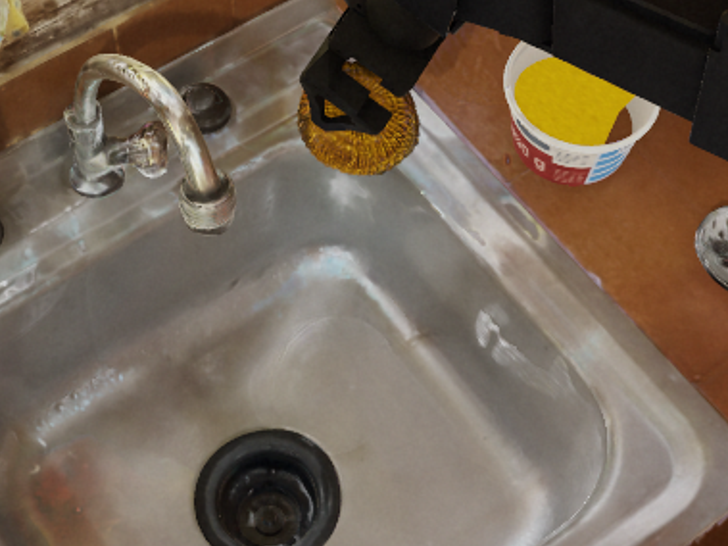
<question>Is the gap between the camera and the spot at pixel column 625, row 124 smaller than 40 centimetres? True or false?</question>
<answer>False</answer>
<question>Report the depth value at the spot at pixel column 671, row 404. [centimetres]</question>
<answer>About 94.8 centimetres</answer>
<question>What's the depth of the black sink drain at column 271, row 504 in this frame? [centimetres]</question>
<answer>About 111.8 centimetres</answer>
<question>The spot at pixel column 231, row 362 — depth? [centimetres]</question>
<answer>About 112.1 centimetres</answer>
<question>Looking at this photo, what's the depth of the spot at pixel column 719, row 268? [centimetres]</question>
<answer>About 98.2 centimetres</answer>
